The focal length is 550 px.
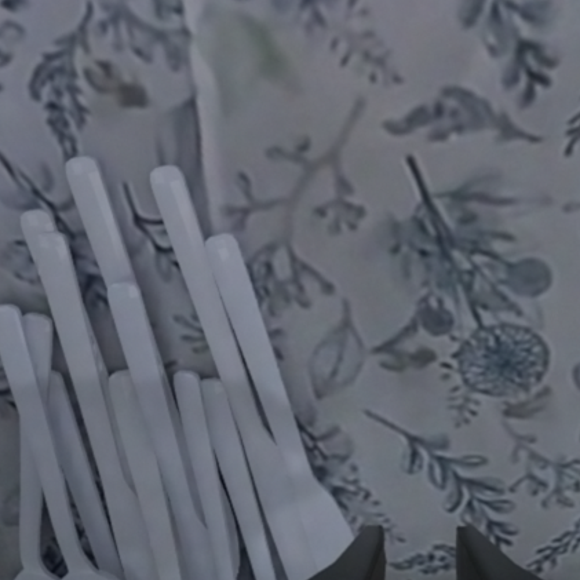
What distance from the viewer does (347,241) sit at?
0.169 meters

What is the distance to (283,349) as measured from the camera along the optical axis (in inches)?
7.62

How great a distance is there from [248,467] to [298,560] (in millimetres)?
44

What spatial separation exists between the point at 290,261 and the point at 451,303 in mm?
53

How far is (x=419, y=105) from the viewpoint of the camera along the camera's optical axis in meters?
0.142

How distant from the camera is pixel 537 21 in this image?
0.123 meters

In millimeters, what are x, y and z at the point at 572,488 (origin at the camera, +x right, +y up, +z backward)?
(103, -69, -197)

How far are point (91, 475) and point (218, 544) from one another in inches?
2.05

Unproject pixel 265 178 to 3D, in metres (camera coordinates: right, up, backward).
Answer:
(-0.006, 0.035, -0.164)

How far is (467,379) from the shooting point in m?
0.184

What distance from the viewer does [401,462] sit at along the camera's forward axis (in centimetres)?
20.7

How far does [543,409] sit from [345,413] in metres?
0.068

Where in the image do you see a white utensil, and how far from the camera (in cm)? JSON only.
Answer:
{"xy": [123, 312], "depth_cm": 18.8}

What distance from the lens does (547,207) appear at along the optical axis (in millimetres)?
148

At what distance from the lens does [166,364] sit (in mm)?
207
